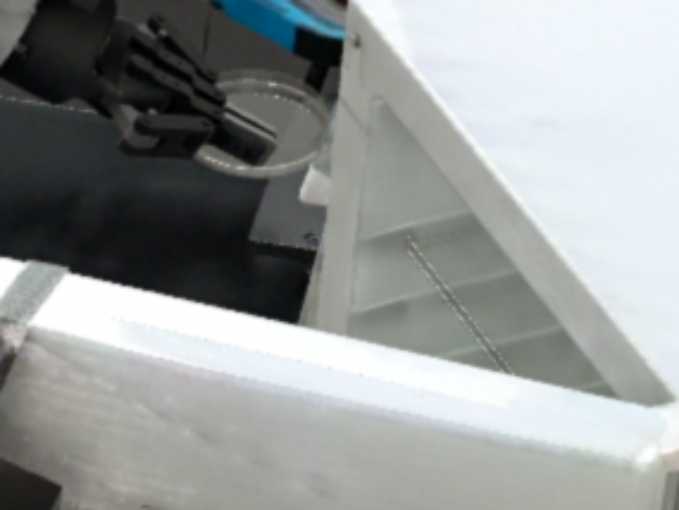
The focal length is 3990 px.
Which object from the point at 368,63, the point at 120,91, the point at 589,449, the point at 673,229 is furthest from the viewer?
the point at 120,91

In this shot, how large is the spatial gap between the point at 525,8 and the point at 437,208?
11.7 centimetres

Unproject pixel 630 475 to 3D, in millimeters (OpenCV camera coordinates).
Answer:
(116, 88, 1591)

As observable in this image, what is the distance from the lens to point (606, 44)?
1.819 meters

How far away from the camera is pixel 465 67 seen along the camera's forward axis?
1796 millimetres

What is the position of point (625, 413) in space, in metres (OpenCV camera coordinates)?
(0.116, 0.064, 1.613)

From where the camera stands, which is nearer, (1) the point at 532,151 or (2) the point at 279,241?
(1) the point at 532,151

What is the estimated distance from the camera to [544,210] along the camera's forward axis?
5.628 feet

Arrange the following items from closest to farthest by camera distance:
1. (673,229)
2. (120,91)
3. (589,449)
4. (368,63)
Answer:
(589,449), (673,229), (368,63), (120,91)

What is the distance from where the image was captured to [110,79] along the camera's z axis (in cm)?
234.6

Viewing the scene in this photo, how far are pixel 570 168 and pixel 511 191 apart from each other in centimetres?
3.2

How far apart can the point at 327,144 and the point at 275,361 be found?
2.249 ft

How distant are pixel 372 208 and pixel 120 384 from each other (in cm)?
28.0

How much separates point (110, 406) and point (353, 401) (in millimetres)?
105

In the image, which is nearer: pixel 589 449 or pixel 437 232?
pixel 589 449

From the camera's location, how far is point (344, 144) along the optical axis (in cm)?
188.0

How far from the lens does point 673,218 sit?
1.716 m

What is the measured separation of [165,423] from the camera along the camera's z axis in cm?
163.5

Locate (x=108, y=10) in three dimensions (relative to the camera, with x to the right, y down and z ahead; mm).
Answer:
(-136, -144, 2349)

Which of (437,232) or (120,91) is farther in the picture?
(120,91)

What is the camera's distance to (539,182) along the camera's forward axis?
1.731 m

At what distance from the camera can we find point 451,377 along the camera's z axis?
5.325ft

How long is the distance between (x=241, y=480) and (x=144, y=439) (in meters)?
0.044
